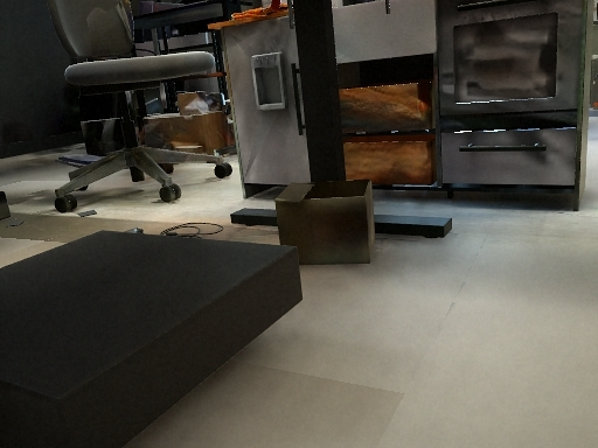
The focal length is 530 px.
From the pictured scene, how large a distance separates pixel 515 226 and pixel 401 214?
0.308 m

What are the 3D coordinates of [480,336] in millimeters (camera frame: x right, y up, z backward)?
(267, -165, -783)

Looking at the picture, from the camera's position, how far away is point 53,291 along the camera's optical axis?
28.74 inches

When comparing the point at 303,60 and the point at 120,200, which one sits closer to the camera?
the point at 303,60

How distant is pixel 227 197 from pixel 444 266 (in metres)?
1.001

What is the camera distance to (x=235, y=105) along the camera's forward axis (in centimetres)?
174.4

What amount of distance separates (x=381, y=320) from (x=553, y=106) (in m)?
0.762

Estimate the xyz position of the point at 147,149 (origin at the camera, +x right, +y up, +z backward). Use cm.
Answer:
(-60.2, 29.5, -212.5)

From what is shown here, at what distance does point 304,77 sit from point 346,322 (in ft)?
2.134

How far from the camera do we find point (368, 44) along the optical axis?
144.5 centimetres

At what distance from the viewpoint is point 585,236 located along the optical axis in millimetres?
1140

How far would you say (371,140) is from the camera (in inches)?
70.38

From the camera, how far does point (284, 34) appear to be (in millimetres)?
1558

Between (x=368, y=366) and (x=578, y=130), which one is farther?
(x=578, y=130)

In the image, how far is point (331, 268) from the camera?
43.69 inches

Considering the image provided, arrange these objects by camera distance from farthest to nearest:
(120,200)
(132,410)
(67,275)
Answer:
(120,200) > (67,275) > (132,410)

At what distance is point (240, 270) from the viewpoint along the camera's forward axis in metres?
0.732
